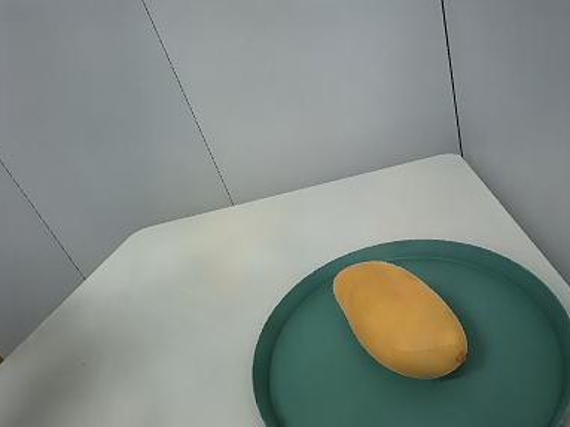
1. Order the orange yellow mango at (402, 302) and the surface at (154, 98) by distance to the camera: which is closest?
The orange yellow mango at (402, 302)
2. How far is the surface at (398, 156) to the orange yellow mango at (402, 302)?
397 mm
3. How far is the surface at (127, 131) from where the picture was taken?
648 mm
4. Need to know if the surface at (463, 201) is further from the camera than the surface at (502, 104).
Yes
